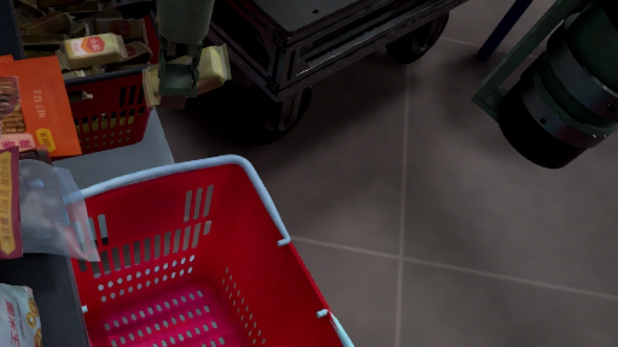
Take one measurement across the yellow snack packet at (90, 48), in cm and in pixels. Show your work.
True size ≈ 4.1 cm
Opposite edges: (88, 36), (93, 66)
Size in pixels = √((93 − 88)² + (66 − 36)²) = 30 px
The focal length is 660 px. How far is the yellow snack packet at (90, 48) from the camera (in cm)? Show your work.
Depth = focal length × true size ÷ size in pixels = 660 × 4.1 ÷ 30 = 90.2 cm
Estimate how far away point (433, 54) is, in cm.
146.9
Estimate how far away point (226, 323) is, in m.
0.894
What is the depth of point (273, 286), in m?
0.796
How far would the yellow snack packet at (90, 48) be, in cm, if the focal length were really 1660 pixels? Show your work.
Depth = focal length × true size ÷ size in pixels = 1660 × 4.1 ÷ 30 = 226.9 cm
